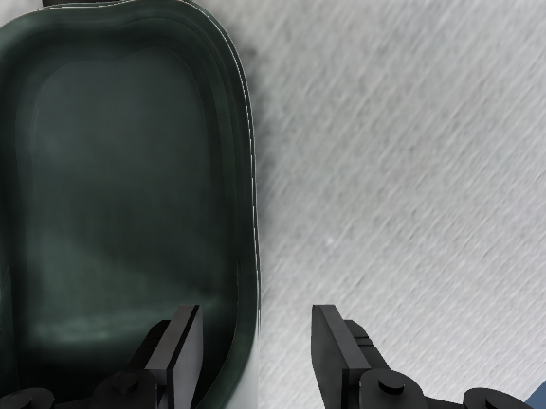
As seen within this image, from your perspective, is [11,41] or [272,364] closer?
[11,41]

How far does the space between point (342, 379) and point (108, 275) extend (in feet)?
0.316

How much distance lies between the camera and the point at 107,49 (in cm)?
10.1

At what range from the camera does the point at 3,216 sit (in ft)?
0.343

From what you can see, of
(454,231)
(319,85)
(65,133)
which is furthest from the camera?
(454,231)

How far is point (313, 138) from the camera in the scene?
0.476 ft

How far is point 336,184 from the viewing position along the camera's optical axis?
0.155 meters

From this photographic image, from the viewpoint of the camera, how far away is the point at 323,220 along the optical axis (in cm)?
16.0

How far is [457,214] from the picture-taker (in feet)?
0.579

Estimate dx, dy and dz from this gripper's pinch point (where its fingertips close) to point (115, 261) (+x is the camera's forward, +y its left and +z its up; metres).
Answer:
(0.019, 0.056, 0.021)

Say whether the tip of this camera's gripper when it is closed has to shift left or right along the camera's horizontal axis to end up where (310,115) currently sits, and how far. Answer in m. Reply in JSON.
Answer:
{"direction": "right", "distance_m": 0.021}

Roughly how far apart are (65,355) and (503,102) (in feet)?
0.732

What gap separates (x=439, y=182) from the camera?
16.7 centimetres

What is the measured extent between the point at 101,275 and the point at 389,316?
0.150 metres

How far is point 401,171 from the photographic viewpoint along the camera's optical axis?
0.526 feet

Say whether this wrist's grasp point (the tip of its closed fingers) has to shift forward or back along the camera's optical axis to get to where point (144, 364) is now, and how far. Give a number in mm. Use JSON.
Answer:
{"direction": "back", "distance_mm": 26}

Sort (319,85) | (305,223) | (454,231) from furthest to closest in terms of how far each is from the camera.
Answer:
(454,231) → (305,223) → (319,85)

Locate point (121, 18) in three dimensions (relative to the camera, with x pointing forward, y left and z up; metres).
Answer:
(0.090, 0.042, 0.051)

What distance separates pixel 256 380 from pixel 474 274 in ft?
0.437

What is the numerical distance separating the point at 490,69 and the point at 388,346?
152 mm

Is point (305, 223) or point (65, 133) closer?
point (65, 133)

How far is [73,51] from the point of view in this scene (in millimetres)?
99

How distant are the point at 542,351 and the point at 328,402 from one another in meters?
0.215

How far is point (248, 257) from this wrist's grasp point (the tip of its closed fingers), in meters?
0.030

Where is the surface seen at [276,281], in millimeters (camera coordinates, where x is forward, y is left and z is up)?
(166, -1, -38)

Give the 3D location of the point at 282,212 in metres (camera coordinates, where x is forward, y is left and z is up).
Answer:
(0.154, -0.004, -0.004)
